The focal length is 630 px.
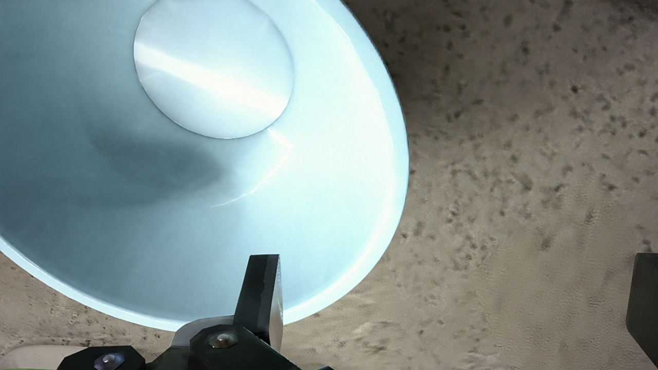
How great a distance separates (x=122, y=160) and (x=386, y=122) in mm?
156

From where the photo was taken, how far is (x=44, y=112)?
0.283 m

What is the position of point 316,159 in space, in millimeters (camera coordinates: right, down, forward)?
(-6, -12, 296)

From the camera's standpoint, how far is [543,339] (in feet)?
1.230

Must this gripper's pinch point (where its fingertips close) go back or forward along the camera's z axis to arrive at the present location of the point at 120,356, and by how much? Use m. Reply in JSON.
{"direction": "back", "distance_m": 0.064}

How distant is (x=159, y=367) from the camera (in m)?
0.114

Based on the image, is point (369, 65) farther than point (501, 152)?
No

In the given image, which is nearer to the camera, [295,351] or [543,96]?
[543,96]

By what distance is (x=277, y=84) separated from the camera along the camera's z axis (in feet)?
0.972

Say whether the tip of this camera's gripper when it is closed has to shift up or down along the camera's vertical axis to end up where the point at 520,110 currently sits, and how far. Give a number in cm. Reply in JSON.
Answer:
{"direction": "up", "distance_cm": 5.6}

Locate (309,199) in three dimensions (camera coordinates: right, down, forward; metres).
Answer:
(-0.009, 0.007, 0.295)

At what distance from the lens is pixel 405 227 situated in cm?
33.9

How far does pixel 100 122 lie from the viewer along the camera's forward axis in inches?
11.93

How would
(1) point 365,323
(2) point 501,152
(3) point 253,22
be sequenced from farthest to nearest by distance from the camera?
(1) point 365,323 > (2) point 501,152 > (3) point 253,22

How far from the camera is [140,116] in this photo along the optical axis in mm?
310

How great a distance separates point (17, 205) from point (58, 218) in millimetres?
19

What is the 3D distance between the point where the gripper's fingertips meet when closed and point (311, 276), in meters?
0.110

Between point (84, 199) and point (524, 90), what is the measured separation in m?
0.208

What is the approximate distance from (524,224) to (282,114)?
0.448 feet

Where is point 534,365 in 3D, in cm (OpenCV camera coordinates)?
(12.6, 11.0, 38.8)

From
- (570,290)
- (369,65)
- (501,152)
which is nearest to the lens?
(369,65)

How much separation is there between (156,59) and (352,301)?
0.583 feet

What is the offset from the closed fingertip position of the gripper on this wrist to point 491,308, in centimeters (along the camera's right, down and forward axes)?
(6.3, 5.0, 19.5)

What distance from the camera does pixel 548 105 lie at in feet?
0.944

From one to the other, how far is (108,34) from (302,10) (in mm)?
92

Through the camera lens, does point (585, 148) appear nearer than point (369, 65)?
No

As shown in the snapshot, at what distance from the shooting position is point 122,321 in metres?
0.414
